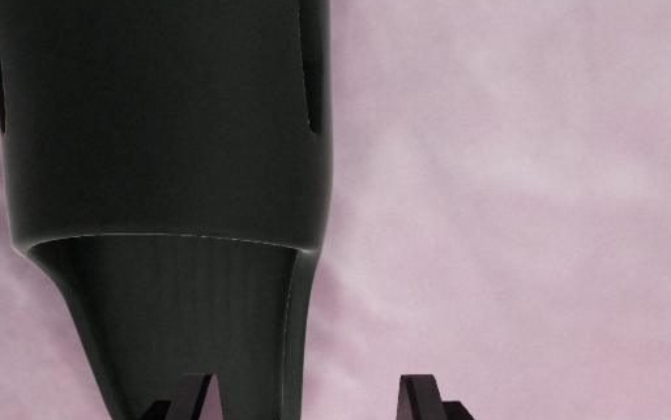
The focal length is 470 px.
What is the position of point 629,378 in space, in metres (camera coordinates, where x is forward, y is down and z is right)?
(0.223, 0.078, 0.136)

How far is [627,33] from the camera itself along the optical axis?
0.17 m

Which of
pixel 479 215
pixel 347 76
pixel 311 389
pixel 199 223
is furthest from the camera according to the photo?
pixel 311 389

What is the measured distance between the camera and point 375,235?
19.5 cm

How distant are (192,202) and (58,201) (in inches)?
1.32

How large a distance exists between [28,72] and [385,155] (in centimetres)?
11.7

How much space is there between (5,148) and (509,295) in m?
0.19

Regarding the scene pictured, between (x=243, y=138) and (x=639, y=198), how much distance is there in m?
0.16

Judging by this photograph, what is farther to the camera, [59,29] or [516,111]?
[516,111]

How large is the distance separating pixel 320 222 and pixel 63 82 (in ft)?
0.25

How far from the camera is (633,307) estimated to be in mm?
208

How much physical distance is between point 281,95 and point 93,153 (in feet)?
0.16

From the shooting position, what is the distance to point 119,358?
0.669 feet

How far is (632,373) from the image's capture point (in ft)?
0.73

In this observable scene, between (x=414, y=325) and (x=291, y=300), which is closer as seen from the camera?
(x=291, y=300)

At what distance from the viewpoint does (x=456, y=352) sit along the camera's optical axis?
0.22 meters

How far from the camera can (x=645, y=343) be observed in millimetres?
216

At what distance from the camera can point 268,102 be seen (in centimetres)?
12.0

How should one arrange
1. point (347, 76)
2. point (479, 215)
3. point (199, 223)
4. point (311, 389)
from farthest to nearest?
point (311, 389) > point (479, 215) > point (347, 76) > point (199, 223)

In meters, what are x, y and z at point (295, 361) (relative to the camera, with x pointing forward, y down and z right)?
(0.185, 0.059, -0.016)

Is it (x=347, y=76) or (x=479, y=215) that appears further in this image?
(x=479, y=215)

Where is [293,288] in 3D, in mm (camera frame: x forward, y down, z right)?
(174, 29, -16)

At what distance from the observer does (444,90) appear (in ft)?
0.57
